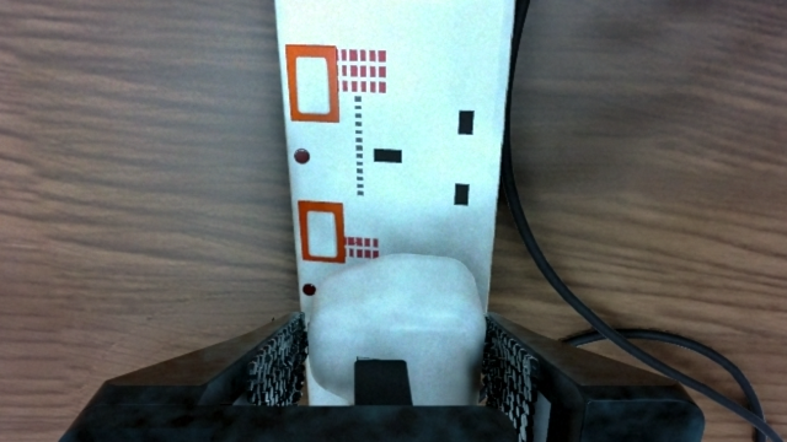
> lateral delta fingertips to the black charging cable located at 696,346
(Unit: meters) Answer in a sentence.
In the left-right direction, the black charging cable located at 696,346 is displaced from the claw by 0.122 m to the right.
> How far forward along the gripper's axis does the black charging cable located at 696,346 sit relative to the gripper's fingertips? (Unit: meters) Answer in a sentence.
Along where the gripper points, the separation between its tips and the black charging cable located at 696,346 is 0.044 m.
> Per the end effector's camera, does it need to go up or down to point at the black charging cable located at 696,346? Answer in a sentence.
Aiming the end effector at the black charging cable located at 696,346 requires, in the camera image, a move down.
